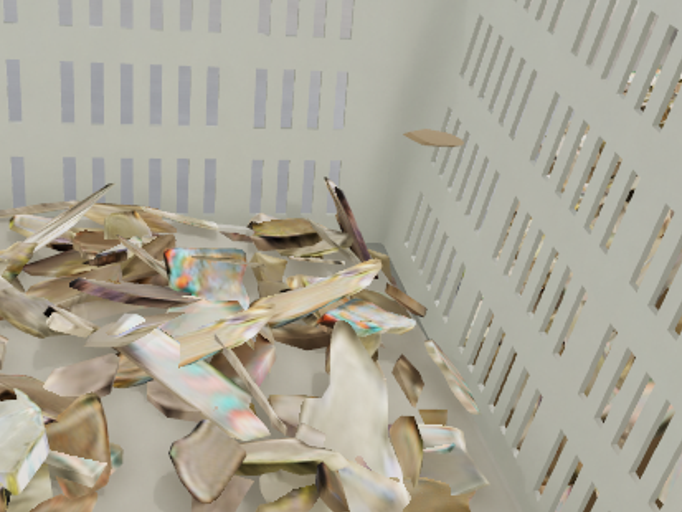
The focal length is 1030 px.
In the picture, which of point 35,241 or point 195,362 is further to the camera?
point 35,241

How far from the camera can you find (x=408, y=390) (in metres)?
0.34

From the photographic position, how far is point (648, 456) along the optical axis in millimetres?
319

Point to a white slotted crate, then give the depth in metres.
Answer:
(398, 10), 0.451 metres

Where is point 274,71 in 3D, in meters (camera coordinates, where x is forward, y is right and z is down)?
(0.449, -0.028, -0.080)

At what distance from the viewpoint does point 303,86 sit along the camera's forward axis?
45.5cm

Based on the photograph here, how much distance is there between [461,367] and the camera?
15.54 inches

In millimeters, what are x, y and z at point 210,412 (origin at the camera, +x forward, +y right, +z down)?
(303, -38, 46)

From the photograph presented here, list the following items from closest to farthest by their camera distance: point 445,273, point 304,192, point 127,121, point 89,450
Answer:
point 89,450 < point 445,273 < point 304,192 < point 127,121

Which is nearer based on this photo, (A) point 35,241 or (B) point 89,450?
(B) point 89,450

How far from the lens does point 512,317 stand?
360 millimetres

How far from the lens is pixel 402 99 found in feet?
1.53

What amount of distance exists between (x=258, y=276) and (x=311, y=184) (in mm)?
171

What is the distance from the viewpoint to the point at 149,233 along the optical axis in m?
0.41

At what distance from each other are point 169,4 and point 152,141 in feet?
0.19

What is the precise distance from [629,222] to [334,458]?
110 mm

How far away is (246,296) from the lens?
14.58 inches

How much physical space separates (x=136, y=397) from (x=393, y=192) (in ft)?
0.67
